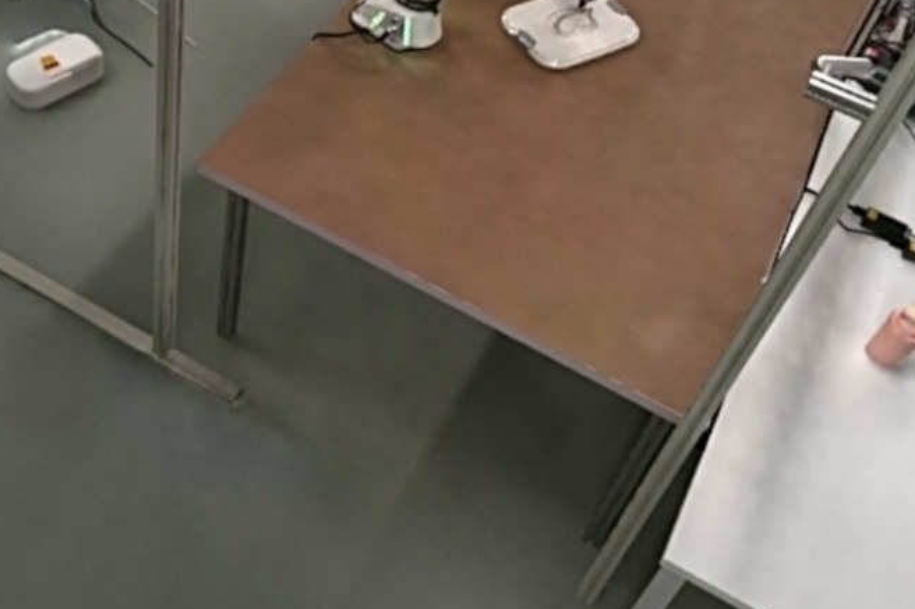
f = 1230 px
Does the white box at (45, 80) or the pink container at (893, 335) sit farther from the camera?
The white box.
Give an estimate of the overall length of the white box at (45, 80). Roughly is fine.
Around 1ft.
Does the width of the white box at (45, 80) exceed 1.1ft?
No.
